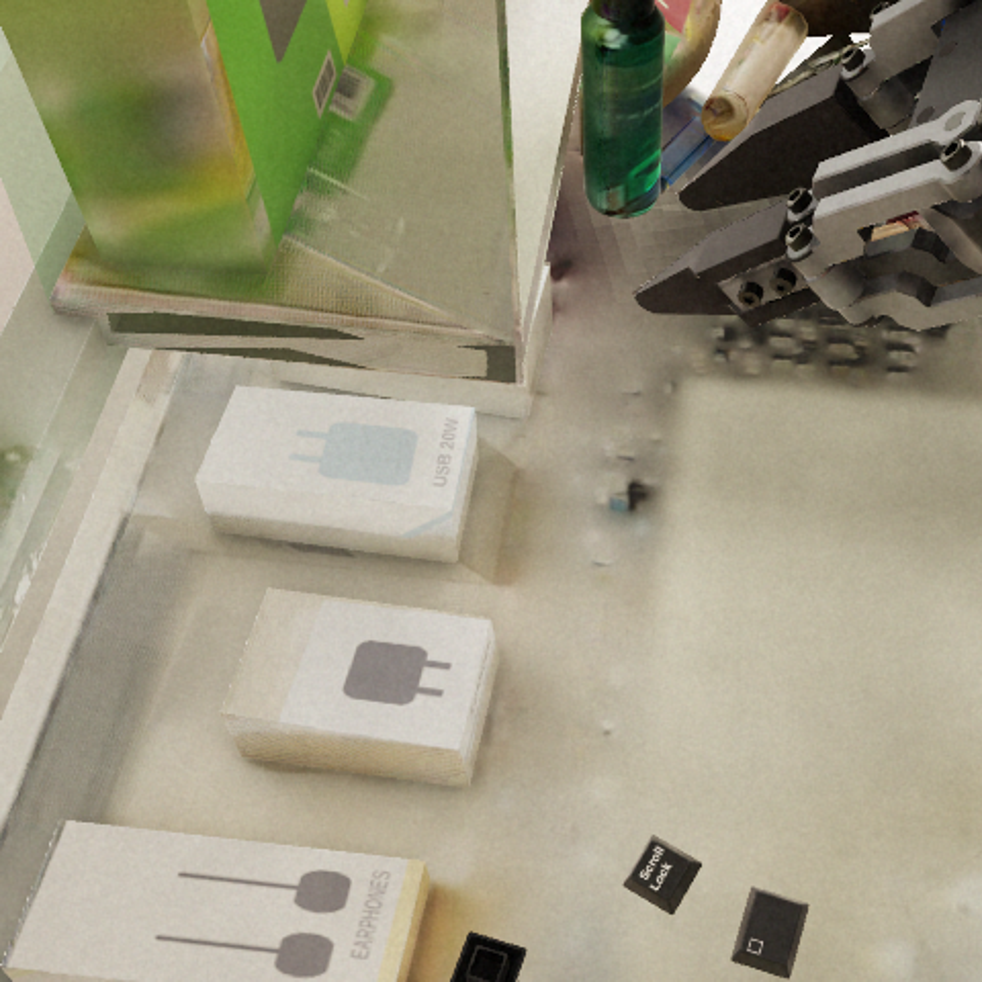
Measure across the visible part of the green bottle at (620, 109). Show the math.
Physical size: about 3.1 cm
Edges: (583, 109), (662, 109)
Size in pixels = 662 - 583 = 79 px
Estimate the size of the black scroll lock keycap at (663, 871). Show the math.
Physical size: about 1.7 cm
Edges: (647, 899), (678, 849)
Size in pixels = sqrt((678 - 647)^2 + (899 - 849)^2) = 59 px
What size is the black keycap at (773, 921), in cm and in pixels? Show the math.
Physical size: about 2.2 cm
Edges: (760, 969), (781, 894)
Size in pixels = sqrt((781 - 760)^2 + (969 - 894)^2) = 78 px
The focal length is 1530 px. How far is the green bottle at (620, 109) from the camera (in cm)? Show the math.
Depth = focal length * physical size / size in pixels = 1530 * 3.1 / 79 = 60.0 cm
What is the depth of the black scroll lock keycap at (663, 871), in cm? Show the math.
Depth = focal length * physical size / size in pixels = 1530 * 1.7 / 59 = 44.1 cm
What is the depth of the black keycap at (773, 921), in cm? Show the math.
Depth = focal length * physical size / size in pixels = 1530 * 2.2 / 78 = 43.2 cm
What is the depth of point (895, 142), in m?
0.30
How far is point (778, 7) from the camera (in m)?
0.69
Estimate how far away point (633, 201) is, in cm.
63.7
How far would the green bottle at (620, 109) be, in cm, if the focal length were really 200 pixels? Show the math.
Depth = focal length * physical size / size in pixels = 200 * 3.1 / 79 = 7.8 cm
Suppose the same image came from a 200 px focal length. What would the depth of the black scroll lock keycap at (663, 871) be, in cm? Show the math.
Depth = focal length * physical size / size in pixels = 200 * 1.7 / 59 = 5.8 cm
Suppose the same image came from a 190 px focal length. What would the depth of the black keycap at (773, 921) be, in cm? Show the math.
Depth = focal length * physical size / size in pixels = 190 * 2.2 / 78 = 5.4 cm
